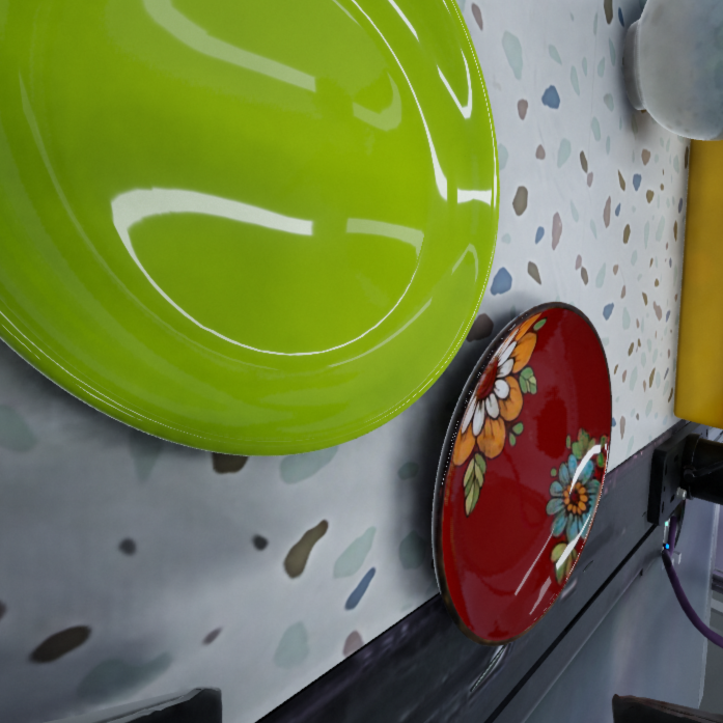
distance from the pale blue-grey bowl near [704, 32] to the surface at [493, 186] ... 17.0 cm
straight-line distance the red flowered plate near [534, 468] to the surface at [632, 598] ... 26.7 cm
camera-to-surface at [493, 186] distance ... 14.5 cm
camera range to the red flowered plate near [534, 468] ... 21.2 cm
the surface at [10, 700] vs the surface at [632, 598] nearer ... The surface at [10, 700]
